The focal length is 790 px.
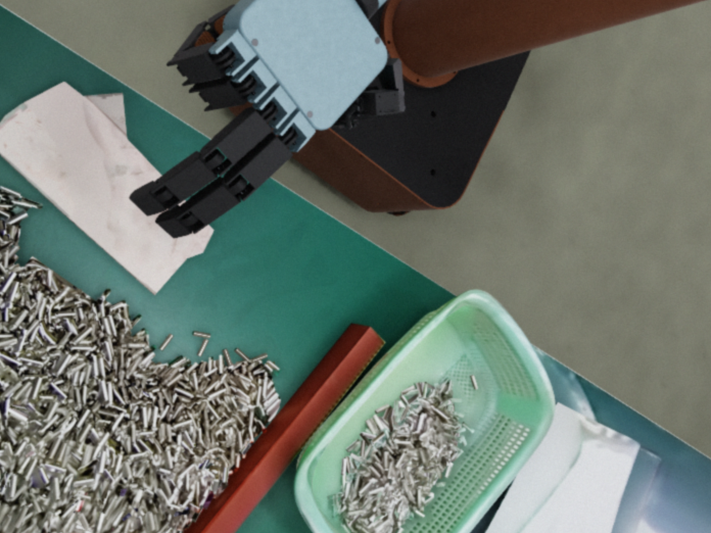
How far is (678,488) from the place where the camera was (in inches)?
45.44

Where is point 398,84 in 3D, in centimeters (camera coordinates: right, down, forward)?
(3.4, -14.3, 61.6)

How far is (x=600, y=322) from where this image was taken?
214.8cm

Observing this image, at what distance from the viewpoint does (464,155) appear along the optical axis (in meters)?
1.513

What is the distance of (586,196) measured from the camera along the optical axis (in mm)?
2107

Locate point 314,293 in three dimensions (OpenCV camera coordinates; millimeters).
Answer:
(-43, 28, 816)

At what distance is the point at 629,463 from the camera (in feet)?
3.427

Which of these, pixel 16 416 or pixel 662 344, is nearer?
pixel 16 416

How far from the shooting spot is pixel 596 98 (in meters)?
2.116

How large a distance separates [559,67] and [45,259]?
166.0cm

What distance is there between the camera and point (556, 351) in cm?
206.1

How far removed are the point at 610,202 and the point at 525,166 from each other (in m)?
0.329

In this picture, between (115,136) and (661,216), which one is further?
(661,216)

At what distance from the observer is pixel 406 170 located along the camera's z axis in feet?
4.724

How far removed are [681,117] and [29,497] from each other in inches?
85.41

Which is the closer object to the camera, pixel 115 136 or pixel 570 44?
pixel 115 136

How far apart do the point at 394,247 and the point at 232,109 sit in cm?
50.5

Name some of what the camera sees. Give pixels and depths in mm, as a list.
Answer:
- whitish folded sheet (67, 150): 675 mm
- red brown bar (357, 349): 803 mm
- green perforated basket (477, 339): 897 mm
